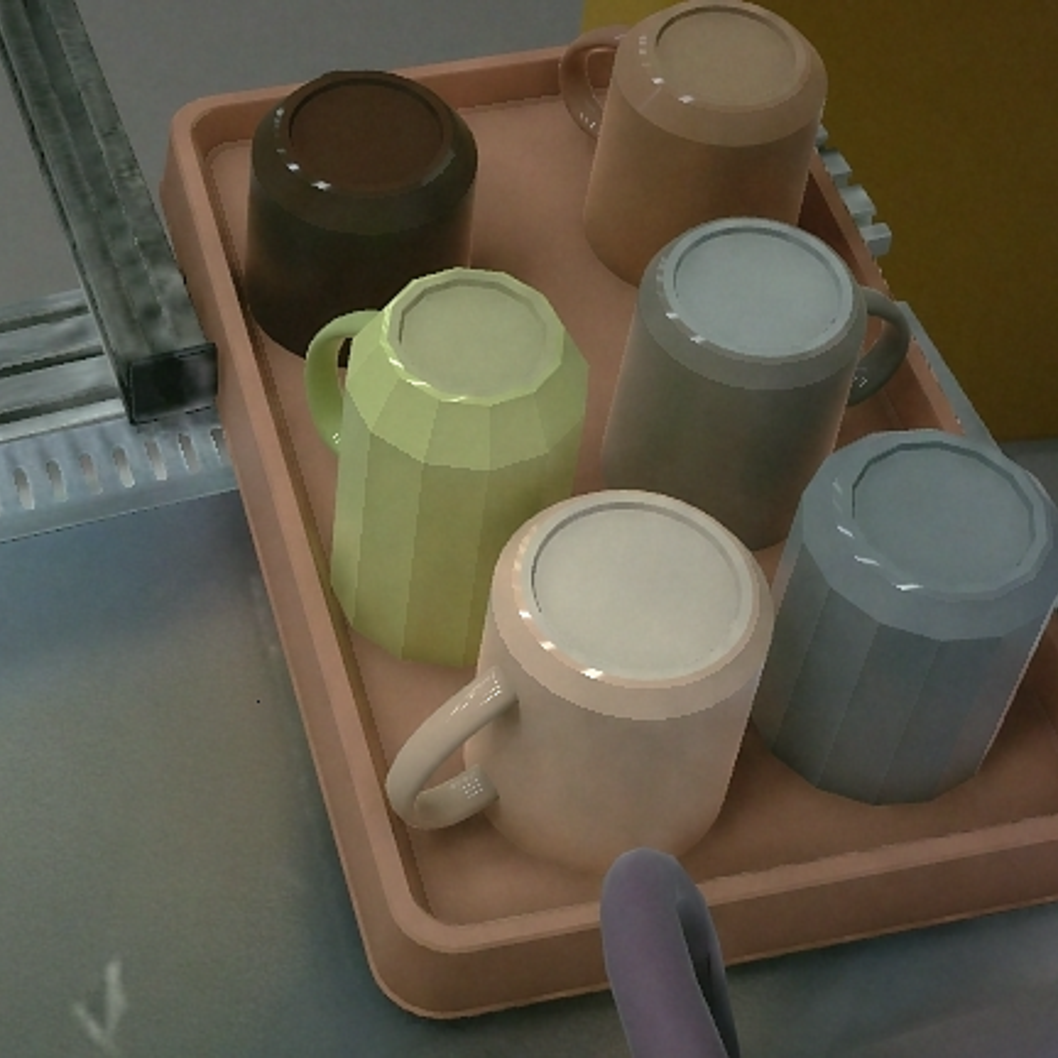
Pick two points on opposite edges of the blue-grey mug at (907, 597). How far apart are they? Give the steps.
Physical size ≈ 11.2 cm
Edges: (820, 790), (978, 441)
Size in pixels = √((978 - 820)² + (790 - 441)²) = 383 px
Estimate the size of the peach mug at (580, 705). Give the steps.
Physical size ≈ 11.1 cm
Edges: (535, 856), (644, 492)
Size in pixels = √((644 - 535)² + (856 - 492)²) = 380 px
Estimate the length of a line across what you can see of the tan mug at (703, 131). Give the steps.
Physical size ≈ 8.1 cm
Edges: (593, 165), (827, 94)
Size in pixels = √((827 - 593)² + (165 - 94)²) = 245 px
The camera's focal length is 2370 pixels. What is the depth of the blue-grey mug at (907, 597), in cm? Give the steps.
Depth = focal length · physical size / size in pixels = 2370 · 11.2 / 383 = 69.3 cm
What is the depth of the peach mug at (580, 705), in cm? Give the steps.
Depth = focal length · physical size / size in pixels = 2370 · 11.1 / 380 = 69.2 cm
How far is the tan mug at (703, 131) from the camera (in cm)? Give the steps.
Depth = focal length · physical size / size in pixels = 2370 · 8.1 / 245 = 78.4 cm
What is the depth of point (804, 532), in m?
0.650
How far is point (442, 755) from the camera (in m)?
0.643
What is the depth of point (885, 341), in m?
0.765
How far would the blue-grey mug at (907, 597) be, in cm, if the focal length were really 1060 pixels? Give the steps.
Depth = focal length · physical size / size in pixels = 1060 · 11.2 / 383 = 31.0 cm
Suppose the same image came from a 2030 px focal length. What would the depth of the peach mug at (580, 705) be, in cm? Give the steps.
Depth = focal length · physical size / size in pixels = 2030 · 11.1 / 380 = 59.3 cm
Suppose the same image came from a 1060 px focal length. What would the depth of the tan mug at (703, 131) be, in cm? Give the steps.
Depth = focal length · physical size / size in pixels = 1060 · 8.1 / 245 = 35.0 cm
